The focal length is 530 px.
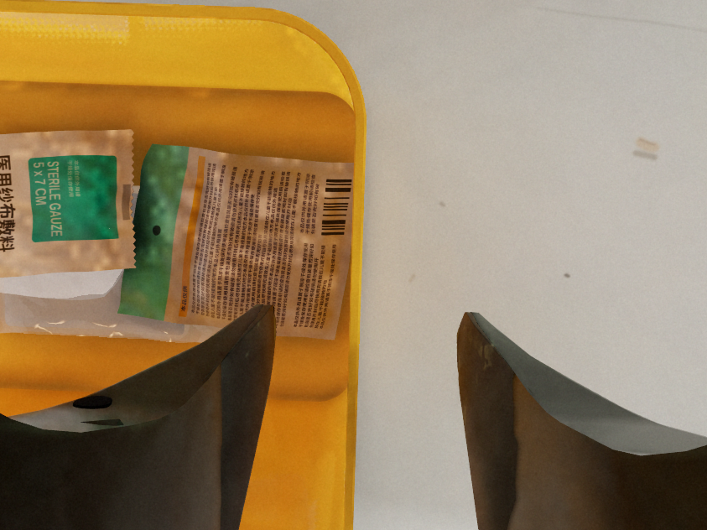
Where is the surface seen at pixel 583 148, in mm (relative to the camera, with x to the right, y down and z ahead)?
(102, -52, 233)

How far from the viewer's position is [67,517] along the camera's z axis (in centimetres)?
5.2

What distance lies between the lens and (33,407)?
25.0 centimetres

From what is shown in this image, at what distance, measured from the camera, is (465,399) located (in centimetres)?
13.5

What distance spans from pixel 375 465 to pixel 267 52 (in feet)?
0.683

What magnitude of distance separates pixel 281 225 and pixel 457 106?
9.2 cm

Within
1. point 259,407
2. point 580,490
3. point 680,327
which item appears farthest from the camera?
point 680,327

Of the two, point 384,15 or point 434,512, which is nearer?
point 384,15

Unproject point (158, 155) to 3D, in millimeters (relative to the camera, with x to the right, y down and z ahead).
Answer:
(-84, -47, 232)

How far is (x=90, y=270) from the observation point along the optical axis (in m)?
0.224

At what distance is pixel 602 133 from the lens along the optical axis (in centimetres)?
23.1

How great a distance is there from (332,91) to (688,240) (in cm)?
17.3

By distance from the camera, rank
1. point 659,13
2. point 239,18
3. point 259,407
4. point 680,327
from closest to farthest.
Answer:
point 239,18 → point 259,407 → point 659,13 → point 680,327

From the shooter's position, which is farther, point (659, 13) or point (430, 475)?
point (430, 475)

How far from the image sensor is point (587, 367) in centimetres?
25.5

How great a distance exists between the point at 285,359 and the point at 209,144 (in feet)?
0.347

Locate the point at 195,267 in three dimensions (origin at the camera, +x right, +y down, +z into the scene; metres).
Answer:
(-0.068, 0.001, 0.233)

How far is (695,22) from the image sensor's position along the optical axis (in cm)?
21.9

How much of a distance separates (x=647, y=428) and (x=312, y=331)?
0.603ft

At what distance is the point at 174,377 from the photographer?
0.091m

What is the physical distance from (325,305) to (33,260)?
0.401 feet

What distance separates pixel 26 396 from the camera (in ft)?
0.852

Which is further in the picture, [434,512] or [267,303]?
[434,512]
